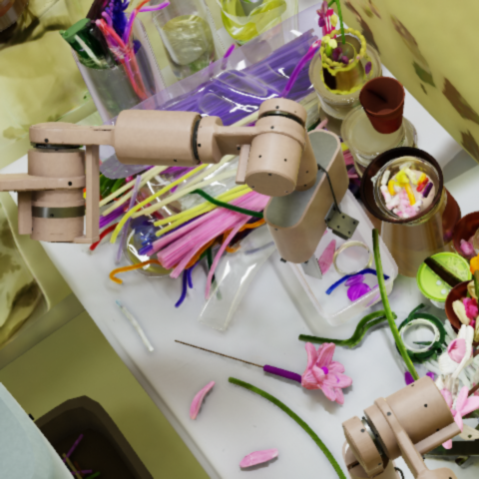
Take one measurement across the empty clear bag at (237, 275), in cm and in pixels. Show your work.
True size ≈ 4.9 cm
Edge pixels: (220, 265), (249, 283)
Size in the image = √((249 - 220)² + (283 - 265)²) = 34 px
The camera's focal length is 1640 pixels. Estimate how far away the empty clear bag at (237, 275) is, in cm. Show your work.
Distance = focal length × true size / size in the image = 1640 × 4.9 / 34 = 236.4 cm
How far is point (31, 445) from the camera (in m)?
1.537
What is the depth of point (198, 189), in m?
2.206
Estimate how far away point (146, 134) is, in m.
1.921
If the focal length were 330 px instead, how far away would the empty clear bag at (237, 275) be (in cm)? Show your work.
Distance = focal length × true size / size in the image = 330 × 4.9 / 34 = 47.6 cm
